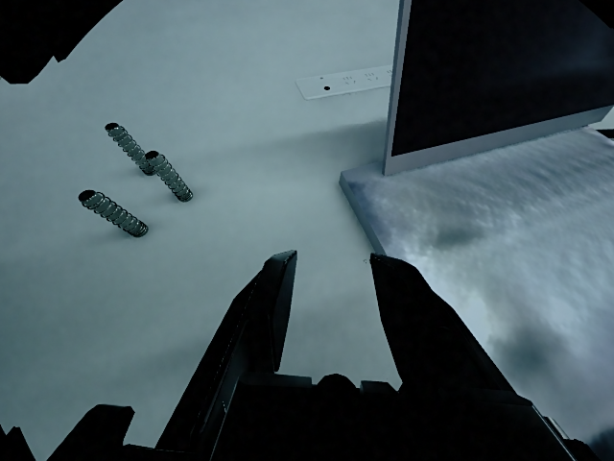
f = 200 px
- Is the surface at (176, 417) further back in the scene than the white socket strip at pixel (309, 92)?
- No.
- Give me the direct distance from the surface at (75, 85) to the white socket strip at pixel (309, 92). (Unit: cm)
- I'd say 37.7 cm.
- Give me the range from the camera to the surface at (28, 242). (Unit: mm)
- It's about 203 mm away.
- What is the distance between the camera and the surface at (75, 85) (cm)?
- 32.9 cm from the camera.
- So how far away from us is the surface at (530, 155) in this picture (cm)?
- Maybe 25.0 cm.
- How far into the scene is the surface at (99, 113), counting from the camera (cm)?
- Around 29.7 cm.
